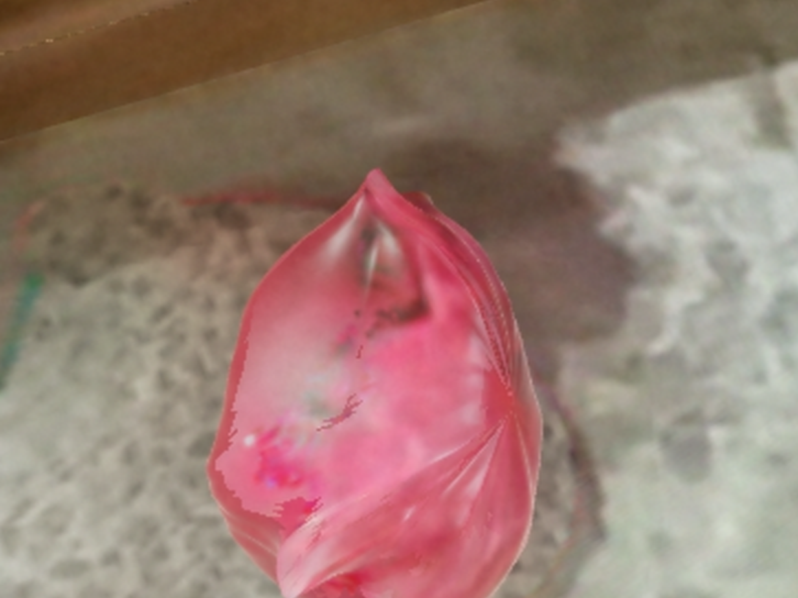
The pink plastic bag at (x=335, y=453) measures 6 inches across.
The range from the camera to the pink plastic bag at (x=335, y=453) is 19 inches.
